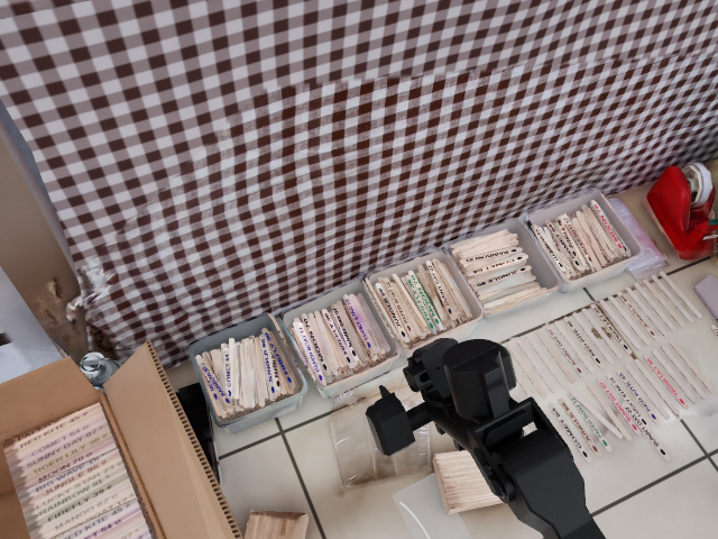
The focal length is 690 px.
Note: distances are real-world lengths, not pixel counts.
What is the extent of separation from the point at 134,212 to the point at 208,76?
0.202 m

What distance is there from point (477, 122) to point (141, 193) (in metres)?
0.467

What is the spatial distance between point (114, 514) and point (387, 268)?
58.8 cm

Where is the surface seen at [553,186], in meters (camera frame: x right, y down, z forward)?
(0.352, -0.149, 1.238)

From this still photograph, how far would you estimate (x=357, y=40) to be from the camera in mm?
737

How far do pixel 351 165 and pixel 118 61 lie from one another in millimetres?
370

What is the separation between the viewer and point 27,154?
992mm

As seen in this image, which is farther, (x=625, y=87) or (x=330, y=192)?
(x=625, y=87)

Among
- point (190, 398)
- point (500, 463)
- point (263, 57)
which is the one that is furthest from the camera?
point (190, 398)

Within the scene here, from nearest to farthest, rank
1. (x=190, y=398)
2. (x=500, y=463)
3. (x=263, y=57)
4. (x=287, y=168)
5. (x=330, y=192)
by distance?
(x=500, y=463), (x=263, y=57), (x=287, y=168), (x=330, y=192), (x=190, y=398)

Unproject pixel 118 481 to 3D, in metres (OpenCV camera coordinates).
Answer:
(-0.318, 0.280, 0.906)

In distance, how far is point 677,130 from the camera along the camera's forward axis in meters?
1.251

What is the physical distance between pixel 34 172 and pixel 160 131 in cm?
41.0

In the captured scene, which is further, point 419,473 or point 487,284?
point 487,284

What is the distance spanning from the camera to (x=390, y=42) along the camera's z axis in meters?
0.761

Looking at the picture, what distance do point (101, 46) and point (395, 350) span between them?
2.288 feet

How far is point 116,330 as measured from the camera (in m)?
0.994

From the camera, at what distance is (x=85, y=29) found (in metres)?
0.582

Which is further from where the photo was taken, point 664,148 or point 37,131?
point 664,148

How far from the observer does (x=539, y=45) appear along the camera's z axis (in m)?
0.879

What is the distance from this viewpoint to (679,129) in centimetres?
125.0

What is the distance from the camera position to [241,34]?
0.661 meters

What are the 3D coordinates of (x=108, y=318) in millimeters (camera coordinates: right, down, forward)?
(-350, 68, 956)
